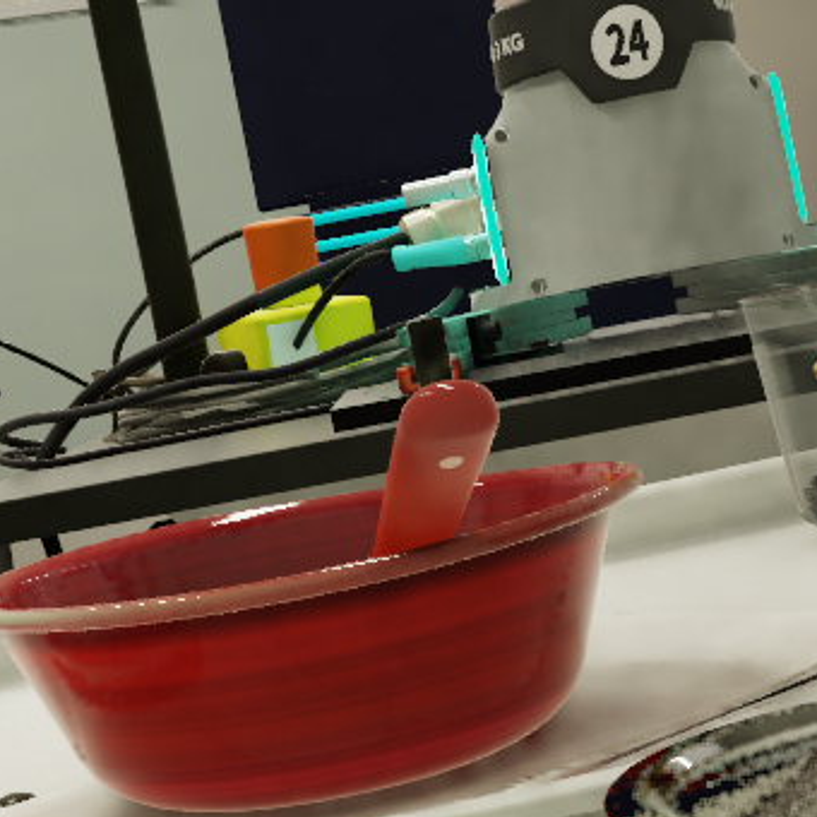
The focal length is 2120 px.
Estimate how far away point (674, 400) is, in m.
0.883
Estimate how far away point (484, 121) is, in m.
1.513
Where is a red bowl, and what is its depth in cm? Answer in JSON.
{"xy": [248, 601], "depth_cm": 42.5}
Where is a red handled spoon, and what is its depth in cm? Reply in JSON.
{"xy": [428, 510], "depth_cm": 41.8}
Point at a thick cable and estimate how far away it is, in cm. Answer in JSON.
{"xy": [92, 397], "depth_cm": 115.4}
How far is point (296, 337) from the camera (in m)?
1.159
